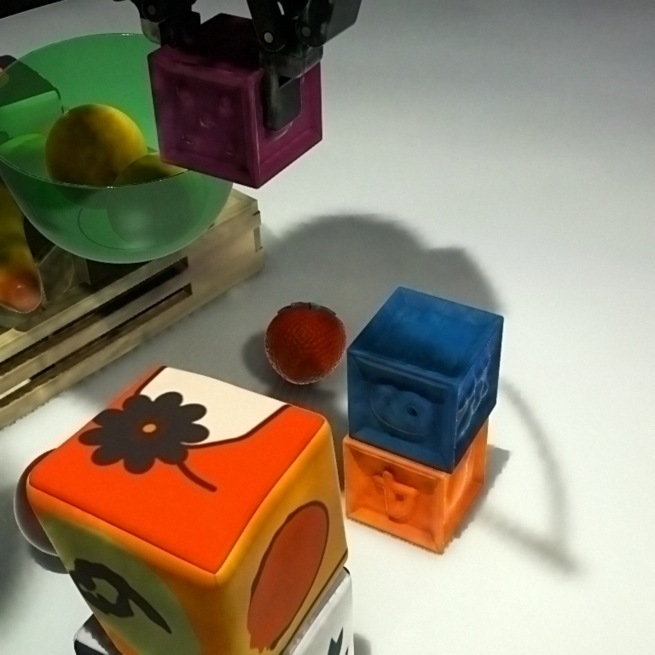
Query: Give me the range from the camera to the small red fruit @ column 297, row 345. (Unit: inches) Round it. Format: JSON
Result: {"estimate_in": 24}
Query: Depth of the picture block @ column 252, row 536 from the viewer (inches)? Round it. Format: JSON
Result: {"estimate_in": 13}
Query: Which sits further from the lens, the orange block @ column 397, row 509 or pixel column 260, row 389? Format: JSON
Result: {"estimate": "pixel column 260, row 389"}
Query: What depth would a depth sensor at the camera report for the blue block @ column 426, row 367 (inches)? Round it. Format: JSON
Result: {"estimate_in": 19}
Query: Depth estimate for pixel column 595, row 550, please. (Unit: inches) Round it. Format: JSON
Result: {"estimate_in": 21}
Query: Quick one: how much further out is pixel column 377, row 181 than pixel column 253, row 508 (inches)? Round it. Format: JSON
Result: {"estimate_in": 18}
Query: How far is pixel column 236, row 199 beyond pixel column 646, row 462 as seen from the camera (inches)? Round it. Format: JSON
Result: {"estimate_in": 5}
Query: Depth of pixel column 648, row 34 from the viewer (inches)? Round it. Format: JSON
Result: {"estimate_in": 39}
